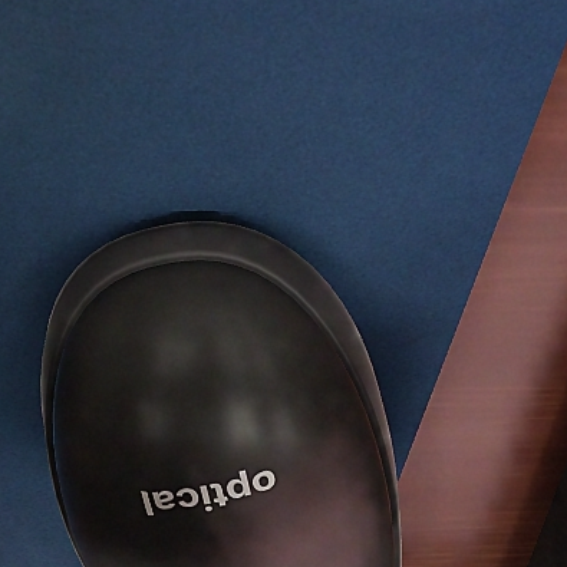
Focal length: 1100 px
Any idea how far the spot at (490,65) is from the black computer mouse at (233,345) (inches)? Number only.
Answer:
2.3
What distance separates the spot at (490,65) from the camera (inches)? Number only.
Answer:
6.7
the camera and the black computer mouse at (233,345) less than 5 in apart? True or false?
Answer:
False.
How far away from the viewer does the spot at (217,345) sit (inches)? Number only.
Answer:
6.7
How far is the spot at (266,26) from the spot at (137,497) (inches)? Number only.
Answer:
3.0
Find the depth of the spot at (537,371). Measure in inches. Number only.
Answer:
8.6
Let me know whether the spot at (85,296) is farther from the camera than 16 in. True or false?
Answer:
False.
Camera distance of the spot at (266,26) (inches)? Number only.
Answer:
6.4
